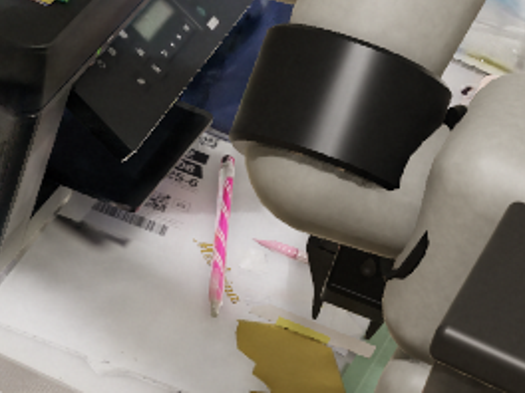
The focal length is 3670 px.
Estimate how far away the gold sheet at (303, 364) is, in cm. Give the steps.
Physical span ~ 6.3 cm
Opposite edges: (246, 355), (339, 371)
Span in pixels = sqrt((339 - 246)**2 + (371 - 355)**2) = 94 px
Distance = focal length * physical span / span in pixels = 3670 * 6.3 / 94 = 246.0 cm
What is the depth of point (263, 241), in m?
2.50
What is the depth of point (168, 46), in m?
2.43
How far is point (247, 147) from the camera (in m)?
1.79
